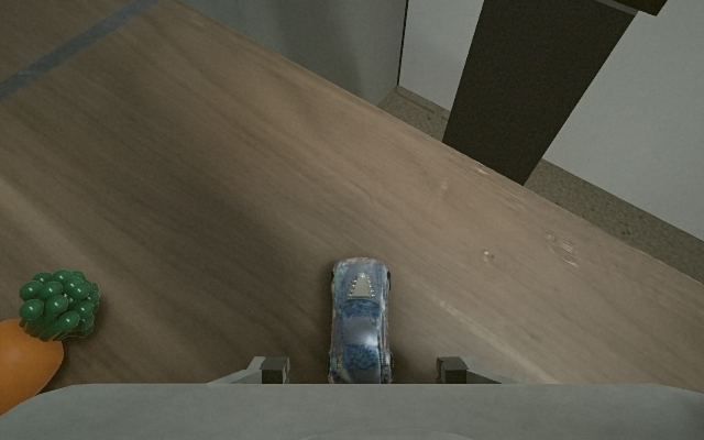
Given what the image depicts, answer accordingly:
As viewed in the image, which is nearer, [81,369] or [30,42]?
[81,369]

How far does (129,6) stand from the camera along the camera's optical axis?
365 mm

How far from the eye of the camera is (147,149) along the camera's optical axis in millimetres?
285

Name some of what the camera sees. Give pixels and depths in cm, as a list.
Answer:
- toy car (369, 289): 21.9 cm

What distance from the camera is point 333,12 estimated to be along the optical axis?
98.2cm

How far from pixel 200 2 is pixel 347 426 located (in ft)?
2.450

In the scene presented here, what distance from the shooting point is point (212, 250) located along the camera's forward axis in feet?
0.809

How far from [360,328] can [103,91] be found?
27.1cm

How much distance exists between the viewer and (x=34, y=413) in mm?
108

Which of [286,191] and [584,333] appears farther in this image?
[286,191]

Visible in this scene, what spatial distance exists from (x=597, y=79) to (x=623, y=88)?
64 millimetres

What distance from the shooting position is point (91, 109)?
303 millimetres

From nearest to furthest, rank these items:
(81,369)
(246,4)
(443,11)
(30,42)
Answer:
(81,369) < (30,42) < (246,4) < (443,11)

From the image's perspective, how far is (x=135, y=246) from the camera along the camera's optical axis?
0.812 ft

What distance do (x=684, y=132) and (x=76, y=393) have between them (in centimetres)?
133.0

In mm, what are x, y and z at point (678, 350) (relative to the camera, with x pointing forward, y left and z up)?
(219, -176, -70)

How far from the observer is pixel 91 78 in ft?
1.047

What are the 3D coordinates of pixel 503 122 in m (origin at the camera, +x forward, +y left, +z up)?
(0.541, -0.202, 0.130)
